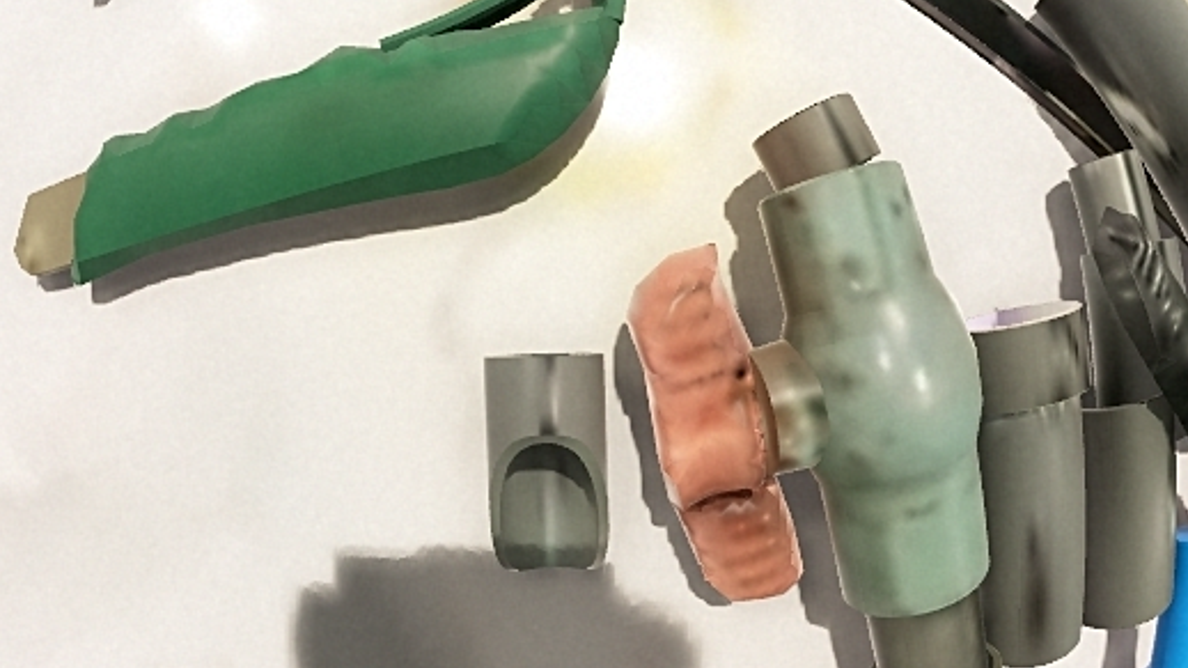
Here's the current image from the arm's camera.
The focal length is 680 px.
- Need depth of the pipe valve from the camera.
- About 10.7 cm.
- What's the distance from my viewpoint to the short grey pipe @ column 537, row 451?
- Roughly 13.9 cm from the viewpoint.
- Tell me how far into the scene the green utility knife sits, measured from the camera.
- 12.7 cm or so.
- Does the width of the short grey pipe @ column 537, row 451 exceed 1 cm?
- yes
